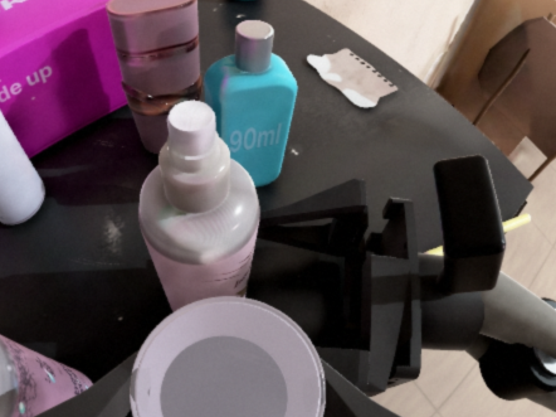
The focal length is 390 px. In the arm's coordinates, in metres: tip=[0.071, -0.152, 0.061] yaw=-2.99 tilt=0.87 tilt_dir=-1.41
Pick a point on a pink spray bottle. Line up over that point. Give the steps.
Pink spray bottle: pixel (219, 228)
Where the gripper would land: (223, 398)
Error right in the picture ≈ -0.004 m
Error up in the picture ≈ 0.052 m
Picture right, in the arm's axes = (cos(yaw), sin(yaw)) = (cos(-2.99), sin(-2.99)) = (-0.989, -0.151)
Picture up, in the arm's axes = (-sin(yaw), cos(yaw)) = (0.151, -0.989)
Move = error right × picture right + error up × picture up = -0.004 × (-0.989, -0.151) + 0.052 × (0.151, -0.989) = (0.012, -0.051) m
Goal = tip + move = (0.071, -0.152) + (0.012, -0.051) = (0.083, -0.203) m
Length of the move = √(0.012² + (-0.051)²) = 0.052 m
Lined up already (within 0.02 m)? 0.052 ≥ 0.02, so no
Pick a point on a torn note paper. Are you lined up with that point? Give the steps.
Torn note paper: pixel (346, 76)
Where the gripper would land: (223, 398)
Error right in the picture ≈ 0.119 m
Error up in the picture ≈ 0.317 m
Picture right, in the arm's axes = (cos(yaw), sin(yaw)) = (cos(-2.99), sin(-2.99)) = (-0.989, -0.151)
Picture up, in the arm's axes = (-sin(yaw), cos(yaw)) = (0.151, -0.989)
Move = error right × picture right + error up × picture up = 0.119 × (-0.989, -0.151) + 0.317 × (0.151, -0.989) = (-0.070, -0.331) m
Goal = tip + move = (0.071, -0.152) + (-0.070, -0.331) = (0.001, -0.483) m
Length of the move = √((-0.070)² + (-0.331)²) = 0.338 m
Lined up (within 0.02 m)? 0.338 ≥ 0.02, so no
